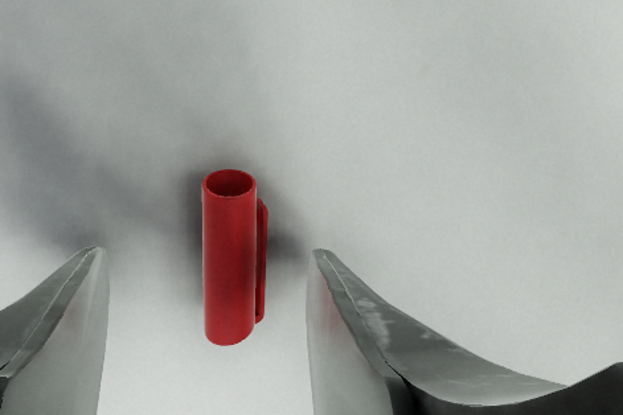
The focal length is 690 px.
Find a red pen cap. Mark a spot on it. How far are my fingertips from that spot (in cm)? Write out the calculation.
Where the fingertips would meet: at (204, 243), depth ~ 14.3 cm
Red pen cap: at (240, 300), depth ~ 14.9 cm
Forward = object depth - fingertip depth = 14.9 - 14.3 = 0.6 cm
Right of the fingertips ~ 0.7 cm
Down from the fingertips ~ 1.3 cm
Distance = sqrt(forward**2 + right**2 + down**2) = sqrt(0.6**2 + 0.7**2 + 1.3**2) = 1.6 cm
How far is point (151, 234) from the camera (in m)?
0.153
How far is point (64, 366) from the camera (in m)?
0.104
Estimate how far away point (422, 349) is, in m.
0.090
